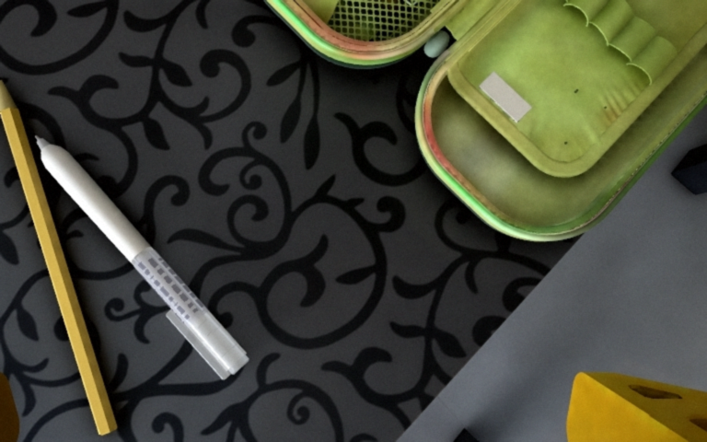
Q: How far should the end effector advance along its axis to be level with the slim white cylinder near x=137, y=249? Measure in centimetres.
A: It's 15 centimetres.
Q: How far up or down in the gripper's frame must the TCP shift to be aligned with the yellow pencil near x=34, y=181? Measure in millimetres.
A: The gripper should go 16 millimetres down.
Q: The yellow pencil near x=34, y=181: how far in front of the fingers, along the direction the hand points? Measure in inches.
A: Close to 6 inches.
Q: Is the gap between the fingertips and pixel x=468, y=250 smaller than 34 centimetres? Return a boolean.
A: True
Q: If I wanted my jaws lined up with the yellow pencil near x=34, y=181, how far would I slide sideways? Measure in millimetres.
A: Close to 131 millimetres left.
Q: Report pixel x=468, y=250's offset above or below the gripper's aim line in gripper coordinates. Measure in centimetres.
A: It's 5 centimetres down.
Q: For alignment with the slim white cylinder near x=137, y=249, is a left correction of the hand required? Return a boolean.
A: True
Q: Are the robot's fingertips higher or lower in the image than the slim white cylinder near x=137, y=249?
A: The robot's fingertips are lower in the image.
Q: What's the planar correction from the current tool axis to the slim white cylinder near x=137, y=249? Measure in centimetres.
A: It's 8 centimetres left and 4 centimetres down.
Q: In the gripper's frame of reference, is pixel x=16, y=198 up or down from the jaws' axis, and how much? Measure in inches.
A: Move the gripper 1 inch down.
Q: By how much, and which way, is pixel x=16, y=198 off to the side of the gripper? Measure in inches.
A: Something like 6 inches left.
